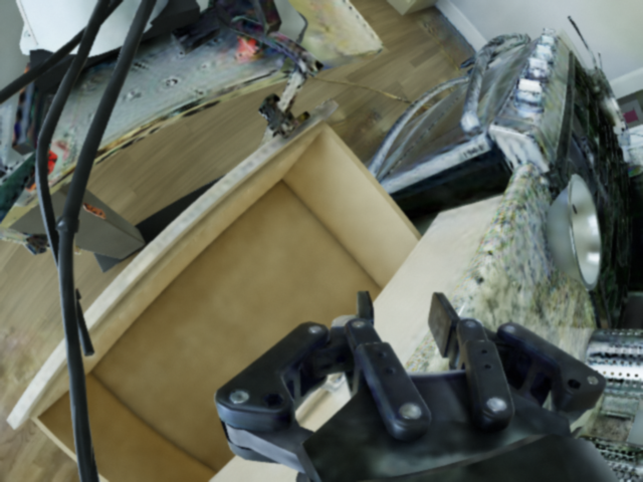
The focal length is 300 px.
For the fingers to line up with the empty silver metal bowl at (576,229), the hand should shift 29.0 cm to the right.
In the gripper frame, the vertical correction needed to align with the spot at pixel (467,153) is 11.1 cm up.
Of the two candidates, the spot at pixel (362,229) and the spot at pixel (125,278), the one nearest the TCP is the spot at pixel (125,278).
Only counting the approach direction, the empty silver metal bowl at (576,229) is forward of the fingertip plane by 17.3 cm.
